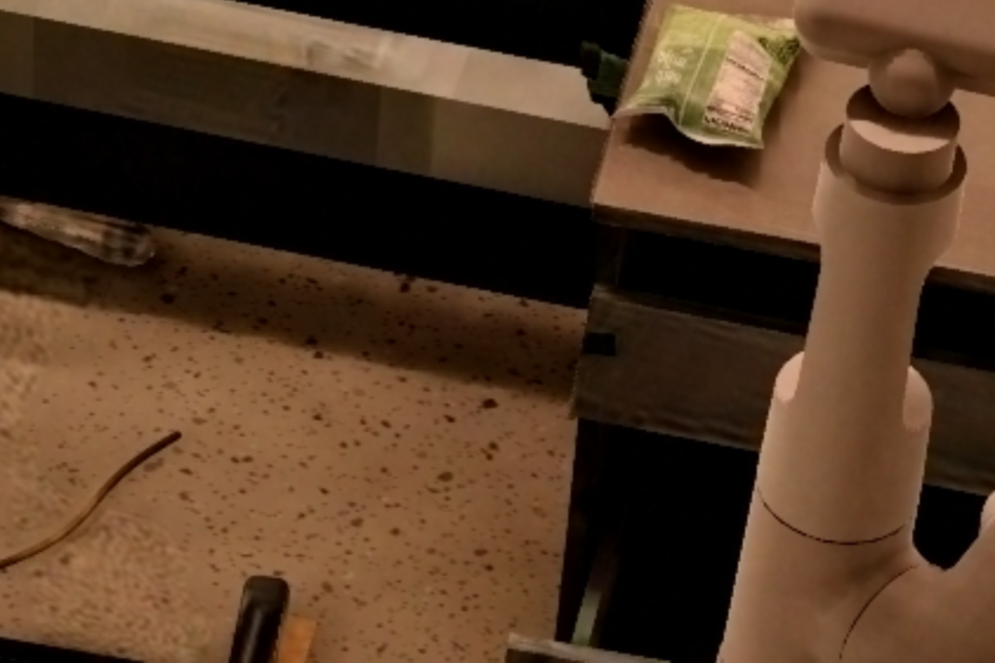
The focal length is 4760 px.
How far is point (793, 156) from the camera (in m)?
4.427
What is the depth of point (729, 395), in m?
4.457
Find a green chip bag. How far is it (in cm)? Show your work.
Location: (713, 81)
Opposite edges: (653, 54), (779, 90)
Span in the image = √((779 − 653)² + (90 − 54)²) = 131 px
Real span ≈ 12.3 cm
Distance from the camera = focal length × real span / span in the image = 4760 × 12.3 / 131 = 446.9 cm
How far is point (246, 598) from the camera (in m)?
5.076
